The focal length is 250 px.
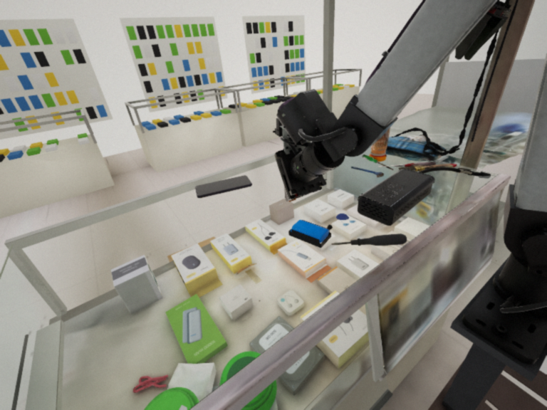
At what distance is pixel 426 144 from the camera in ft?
2.475

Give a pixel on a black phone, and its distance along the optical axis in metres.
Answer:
(245,182), 0.759 metres

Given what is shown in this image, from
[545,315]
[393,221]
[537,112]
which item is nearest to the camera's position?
[537,112]

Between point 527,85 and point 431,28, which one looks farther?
point 527,85

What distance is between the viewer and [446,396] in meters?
0.487

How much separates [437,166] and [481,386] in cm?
53.2

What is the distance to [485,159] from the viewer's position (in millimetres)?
883

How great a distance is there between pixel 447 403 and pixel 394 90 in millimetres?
588

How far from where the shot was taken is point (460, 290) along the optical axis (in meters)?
0.640

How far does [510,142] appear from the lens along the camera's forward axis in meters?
0.982

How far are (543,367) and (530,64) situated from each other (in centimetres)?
135.3

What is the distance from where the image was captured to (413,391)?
0.898 meters

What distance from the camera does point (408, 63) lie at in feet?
0.930

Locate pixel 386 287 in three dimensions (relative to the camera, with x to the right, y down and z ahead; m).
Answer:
(0.197, 0.143, 0.443)

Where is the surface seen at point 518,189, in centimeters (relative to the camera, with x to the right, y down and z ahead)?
(26.4, -1.6, 27.3)

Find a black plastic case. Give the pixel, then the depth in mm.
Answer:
(402,196), 539 mm

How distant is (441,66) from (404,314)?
168.7 cm

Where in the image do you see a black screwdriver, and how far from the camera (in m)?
(380, 242), 0.470 m

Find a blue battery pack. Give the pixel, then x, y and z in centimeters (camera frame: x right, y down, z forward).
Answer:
[302, 228], at (5.8, 4.8, 51.3)

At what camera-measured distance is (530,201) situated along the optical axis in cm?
26.6

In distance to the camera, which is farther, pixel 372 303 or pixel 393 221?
pixel 393 221
